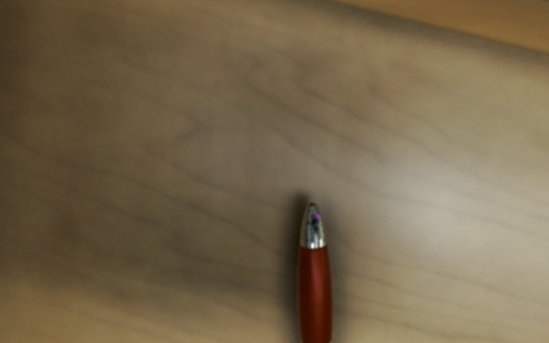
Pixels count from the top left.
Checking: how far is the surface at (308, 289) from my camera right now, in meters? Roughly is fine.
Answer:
around 0.19 meters
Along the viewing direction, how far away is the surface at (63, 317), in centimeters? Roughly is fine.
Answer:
around 21 centimeters
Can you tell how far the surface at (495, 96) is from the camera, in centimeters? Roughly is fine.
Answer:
around 18 centimeters
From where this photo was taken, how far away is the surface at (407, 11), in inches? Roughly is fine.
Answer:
around 6 inches
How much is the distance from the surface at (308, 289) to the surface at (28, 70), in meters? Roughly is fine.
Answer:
around 0.13 meters
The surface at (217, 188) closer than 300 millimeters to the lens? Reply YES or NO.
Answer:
YES
